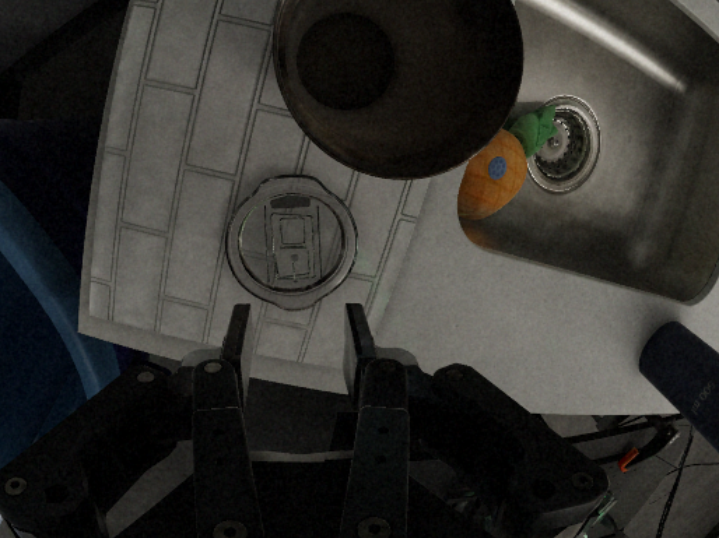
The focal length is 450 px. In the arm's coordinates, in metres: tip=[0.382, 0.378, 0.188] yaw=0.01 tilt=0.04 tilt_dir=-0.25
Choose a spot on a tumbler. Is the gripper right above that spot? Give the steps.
Tumbler: at (435, 90)
Going straight down, the gripper lands at: (288, 215)
Offset right in the picture ≈ 0.069 m
Offset up in the picture ≈ 0.086 m
Picture right, in the arm's axes = (cos(yaw), sin(yaw)) = (cos(0.01), sin(0.01)) = (1.000, 0.010)
Picture up, in the arm's axes = (-sin(yaw), cos(yaw)) = (-0.010, 1.000)
Move = offset right × picture right + offset up × picture up = 0.069 × (1.000, 0.010) + 0.086 × (-0.010, 1.000) = (0.068, 0.087) m
Goal = tip + move = (0.382, 0.378) + (0.068, 0.087) = (0.450, 0.465) m
Length of the move = √(0.068² + 0.087²) = 0.110 m
Lined up (within 0.02 m)? 0.110 ≥ 0.02, so no
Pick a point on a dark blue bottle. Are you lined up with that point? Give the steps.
Dark blue bottle: at (709, 391)
Going straight down, the gripper lands at: (288, 215)
Offset right in the picture ≈ 0.381 m
Offset up in the picture ≈ -0.143 m
Picture right, in the arm's axes = (cos(yaw), sin(yaw)) = (cos(0.01), sin(0.01)) = (1.000, 0.010)
Picture up, in the arm's axes = (-sin(yaw), cos(yaw)) = (-0.010, 1.000)
Move = offset right × picture right + offset up × picture up = 0.381 × (1.000, 0.010) + (-0.143) × (-0.010, 1.000) = (0.382, -0.139) m
Goal = tip + move = (0.382, 0.378) + (0.382, -0.139) = (0.764, 0.239) m
Length of the move = √(0.382² + (-0.139)²) = 0.407 m
Lined up (within 0.02 m)? 0.407 ≥ 0.02, so no
